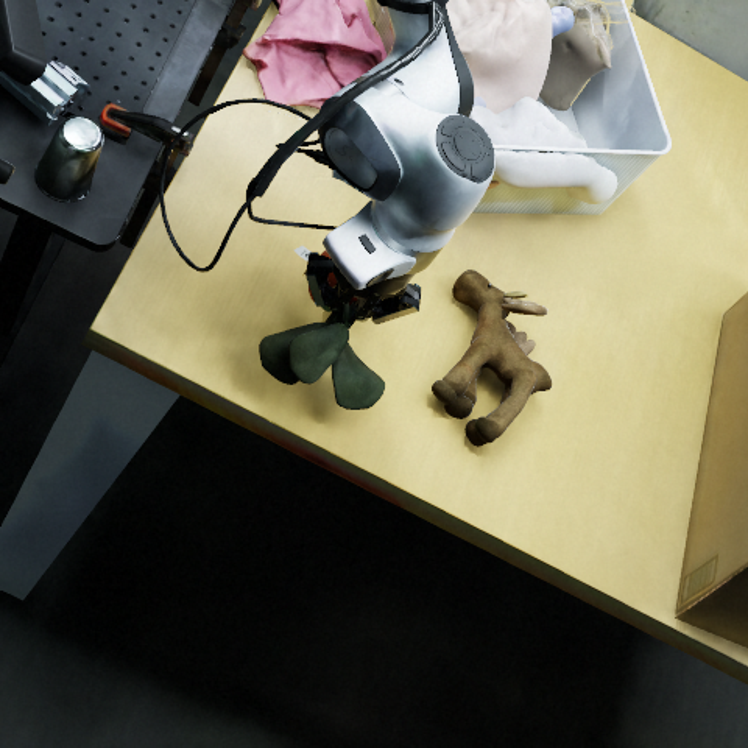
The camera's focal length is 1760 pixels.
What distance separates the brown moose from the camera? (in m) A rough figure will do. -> Roughly 2.1 meters.
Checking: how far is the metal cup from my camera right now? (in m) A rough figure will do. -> Roughly 1.9 meters.
